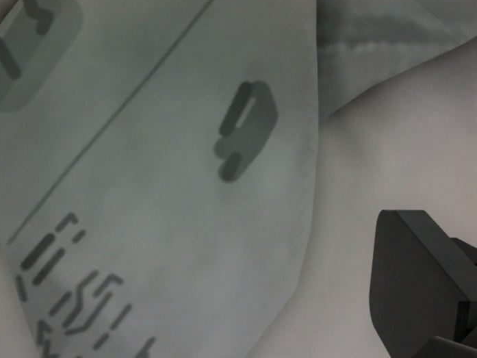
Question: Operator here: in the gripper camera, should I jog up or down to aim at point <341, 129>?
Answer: up

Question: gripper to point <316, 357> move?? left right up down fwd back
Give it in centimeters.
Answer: right by 4.6, then down by 4.8, then forward by 4.1

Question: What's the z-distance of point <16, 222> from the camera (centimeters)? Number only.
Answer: 17.4

